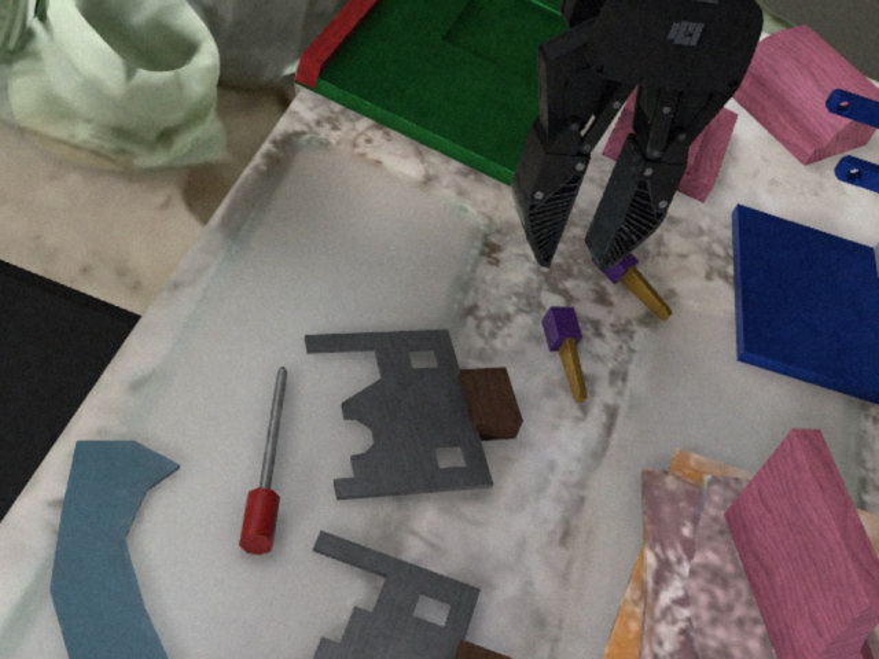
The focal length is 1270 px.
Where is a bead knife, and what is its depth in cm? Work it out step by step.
Location: (427, 422)
Edges: (343, 416), (517, 402)
Size in pixels = sqrt((517 - 343)**2 + (416 - 402)**2) = 175 px
Actual size ~ 8.6 cm
Depth = focal length * actual size / size in pixels = 1270 * 8.6 / 175 = 62.4 cm
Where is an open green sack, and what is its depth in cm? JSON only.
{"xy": [62, 100], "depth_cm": 173.6}
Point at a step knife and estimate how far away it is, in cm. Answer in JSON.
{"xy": [386, 634], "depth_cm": 53.3}
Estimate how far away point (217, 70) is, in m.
1.754
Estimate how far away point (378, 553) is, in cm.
56.0
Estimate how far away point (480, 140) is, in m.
0.766
